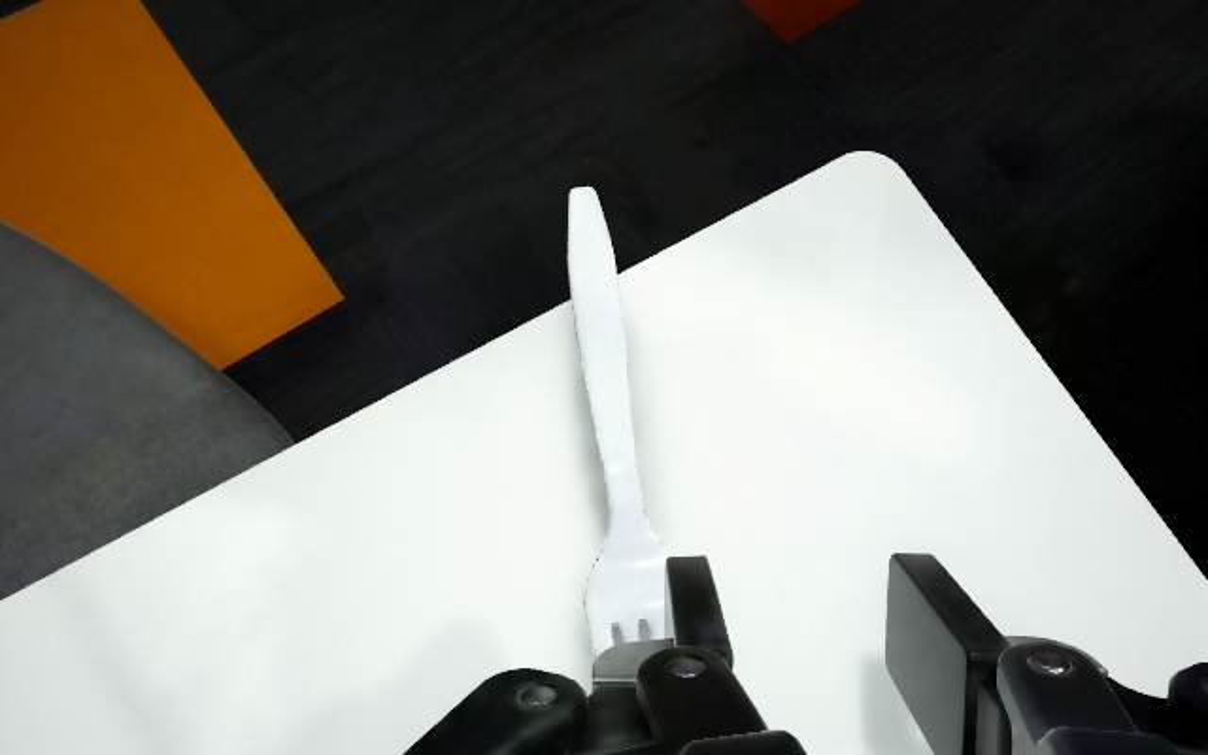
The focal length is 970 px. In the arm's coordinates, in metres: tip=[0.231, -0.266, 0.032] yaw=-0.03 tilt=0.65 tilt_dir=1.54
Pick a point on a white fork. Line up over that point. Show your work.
White fork: at (606, 599)
Spot straight below the gripper: (747, 664)
Offset right in the image: about -0.032 m
Offset up in the image: about 0.015 m
Image right, in the arm's axes = (cos(yaw), sin(yaw)) = (cos(-0.03), sin(-0.03)) = (1.000, -0.030)
Image up, in the arm's axes = (-sin(yaw), cos(yaw)) = (0.030, 1.000)
Move = offset right * image right + offset up * image up = -0.032 * (1.000, -0.030) + 0.015 * (0.030, 1.000) = (-0.032, 0.016) m
Goal = tip + move = (0.231, -0.266) + (-0.032, 0.016) = (0.199, -0.250) m
Length of the move = sqrt((-0.032)^2 + 0.016^2) = 0.036 m
Lined up already (within 0.02 m)? 0.036 >= 0.02, so no
